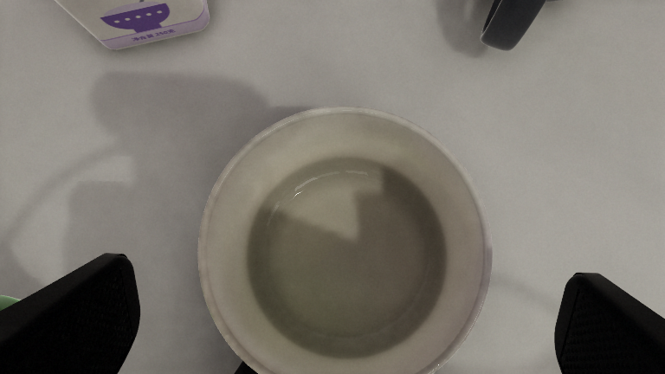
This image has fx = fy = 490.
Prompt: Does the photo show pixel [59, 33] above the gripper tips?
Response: Yes.

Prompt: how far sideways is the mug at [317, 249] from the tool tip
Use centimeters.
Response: 1.6 cm to the left.

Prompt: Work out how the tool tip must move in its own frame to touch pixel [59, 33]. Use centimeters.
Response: 15.2 cm to the left, 4.1 cm up, 15.2 cm forward.

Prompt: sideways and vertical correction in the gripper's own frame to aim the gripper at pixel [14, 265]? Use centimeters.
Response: 15.8 cm to the left, 5.6 cm down.

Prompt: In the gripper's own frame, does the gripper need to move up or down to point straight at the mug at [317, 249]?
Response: Down.

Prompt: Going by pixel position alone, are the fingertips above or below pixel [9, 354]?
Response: Above.

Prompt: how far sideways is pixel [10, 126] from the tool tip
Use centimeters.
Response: 17.0 cm to the left.

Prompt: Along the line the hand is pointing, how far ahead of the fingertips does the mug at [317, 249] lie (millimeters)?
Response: 92 mm.

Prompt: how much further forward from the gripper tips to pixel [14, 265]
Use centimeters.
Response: 8.8 cm.

